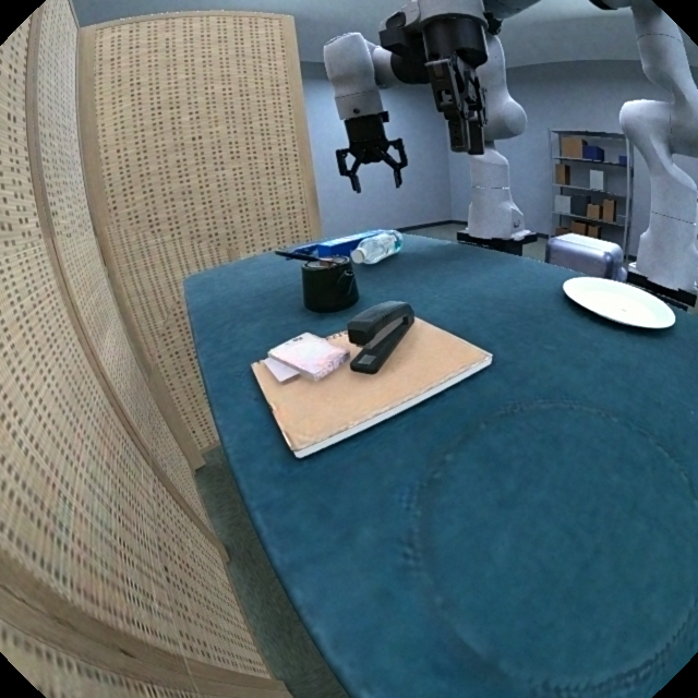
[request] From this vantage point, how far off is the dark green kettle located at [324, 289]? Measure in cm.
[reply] 44.6 centimetres
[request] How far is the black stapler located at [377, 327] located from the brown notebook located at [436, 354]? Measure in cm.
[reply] 7.3 centimetres
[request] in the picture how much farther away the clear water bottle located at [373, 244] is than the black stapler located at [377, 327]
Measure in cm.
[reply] 36.0 centimetres
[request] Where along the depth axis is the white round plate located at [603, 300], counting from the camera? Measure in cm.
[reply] 40.7 centimetres
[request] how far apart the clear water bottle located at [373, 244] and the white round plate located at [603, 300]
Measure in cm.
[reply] 46.5 centimetres
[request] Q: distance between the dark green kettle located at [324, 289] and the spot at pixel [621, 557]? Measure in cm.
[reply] 44.2 centimetres
